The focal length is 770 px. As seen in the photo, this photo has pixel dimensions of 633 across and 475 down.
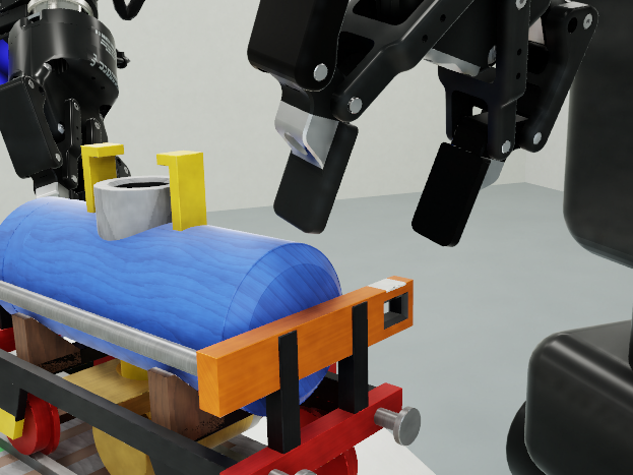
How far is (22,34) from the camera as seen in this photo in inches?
20.97

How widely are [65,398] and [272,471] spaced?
11.3 centimetres

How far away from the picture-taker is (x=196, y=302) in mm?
275

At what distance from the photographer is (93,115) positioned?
1.836ft

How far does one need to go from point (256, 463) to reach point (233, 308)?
5.3 cm

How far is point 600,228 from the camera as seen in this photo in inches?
21.42

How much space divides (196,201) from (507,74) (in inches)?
5.13

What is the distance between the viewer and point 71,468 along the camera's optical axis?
1.253 feet

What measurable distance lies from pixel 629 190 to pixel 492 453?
169.5 cm

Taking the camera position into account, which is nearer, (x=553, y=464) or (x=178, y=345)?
(x=178, y=345)

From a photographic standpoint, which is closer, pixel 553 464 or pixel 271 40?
pixel 271 40

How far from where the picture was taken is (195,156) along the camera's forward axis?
31.0 cm

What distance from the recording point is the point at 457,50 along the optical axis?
0.261 m

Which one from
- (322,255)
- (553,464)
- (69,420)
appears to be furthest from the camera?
(553,464)

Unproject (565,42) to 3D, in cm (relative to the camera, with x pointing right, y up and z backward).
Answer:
(9.4, 7.4, -29.3)

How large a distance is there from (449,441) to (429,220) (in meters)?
1.940

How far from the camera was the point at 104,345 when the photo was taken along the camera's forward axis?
324mm

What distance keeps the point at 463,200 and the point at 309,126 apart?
0.090 m

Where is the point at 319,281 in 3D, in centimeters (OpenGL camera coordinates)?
(0.1, -1.6, -29.0)

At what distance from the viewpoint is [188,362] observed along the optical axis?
257 mm

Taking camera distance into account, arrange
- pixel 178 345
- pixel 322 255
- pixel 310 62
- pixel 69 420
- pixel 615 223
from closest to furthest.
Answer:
pixel 310 62 → pixel 178 345 → pixel 322 255 → pixel 69 420 → pixel 615 223

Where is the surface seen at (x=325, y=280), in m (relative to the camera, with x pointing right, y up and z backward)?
(0.003, -0.016, -0.293)

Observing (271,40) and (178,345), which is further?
(178,345)
